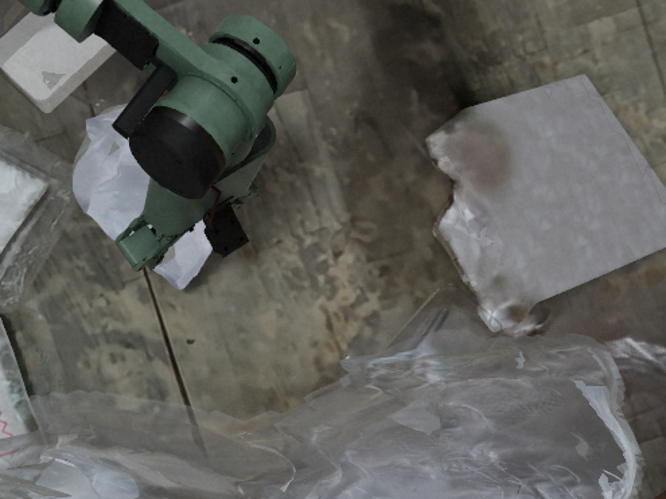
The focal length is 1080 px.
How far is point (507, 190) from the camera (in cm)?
108.0
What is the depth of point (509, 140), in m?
1.085
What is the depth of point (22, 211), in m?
1.027
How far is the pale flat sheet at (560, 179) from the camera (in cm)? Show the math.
Actual size ≈ 22.4 cm
Edges: (439, 242), (633, 143)
Apparent size = √((633 - 439)² + (242 - 143)²) = 218 px
Depth = focal length · actual size / apparent size = 1080 · 22.4 / 218 = 111.0 cm
